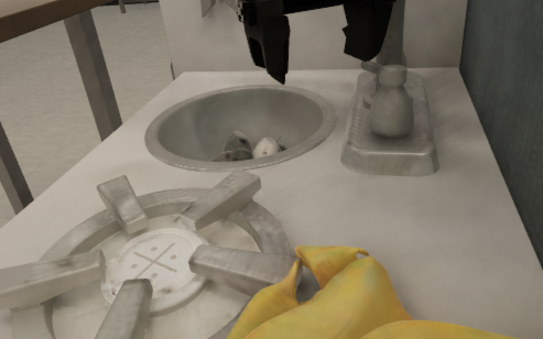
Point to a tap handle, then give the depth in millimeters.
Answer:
[393, 122], 272 millimeters

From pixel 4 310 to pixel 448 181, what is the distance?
24.7 centimetres

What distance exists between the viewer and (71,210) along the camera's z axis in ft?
0.887

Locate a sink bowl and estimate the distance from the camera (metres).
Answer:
(241,109), 0.426 metres

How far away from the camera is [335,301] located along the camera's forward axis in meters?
0.156

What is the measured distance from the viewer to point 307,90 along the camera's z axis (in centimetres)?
39.9

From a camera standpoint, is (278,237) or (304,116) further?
(304,116)

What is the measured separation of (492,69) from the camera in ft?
0.966

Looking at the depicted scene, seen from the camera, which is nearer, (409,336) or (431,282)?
(409,336)

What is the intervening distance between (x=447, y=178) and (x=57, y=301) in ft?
0.733

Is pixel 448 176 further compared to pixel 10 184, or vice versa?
pixel 10 184

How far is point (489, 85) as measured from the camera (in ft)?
0.993

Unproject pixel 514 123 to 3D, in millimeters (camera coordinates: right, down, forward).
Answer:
(136, -26, 245)

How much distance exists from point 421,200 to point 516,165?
54 millimetres

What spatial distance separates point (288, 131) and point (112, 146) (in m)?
0.160

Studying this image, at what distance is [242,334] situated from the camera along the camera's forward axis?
0.145 m

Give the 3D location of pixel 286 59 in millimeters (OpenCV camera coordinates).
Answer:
(8, -62, 238)

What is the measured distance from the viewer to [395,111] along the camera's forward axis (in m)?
0.269

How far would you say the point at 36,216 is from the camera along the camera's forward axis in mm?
269
